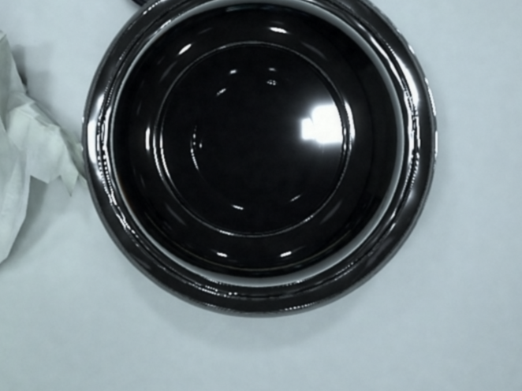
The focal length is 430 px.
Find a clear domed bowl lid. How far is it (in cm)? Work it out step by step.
Position in the image: (249, 158)
Edge pixels: (117, 33), (402, 247)
Size in pixels = √((402 - 117)² + (247 - 33)²) = 356 px
True size ≈ 25.4 cm
Distance = focal length × true size / size in pixels = 430 × 25.4 / 356 = 30.7 cm
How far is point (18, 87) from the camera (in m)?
0.41
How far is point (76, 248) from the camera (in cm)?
41.9
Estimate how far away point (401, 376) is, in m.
0.39
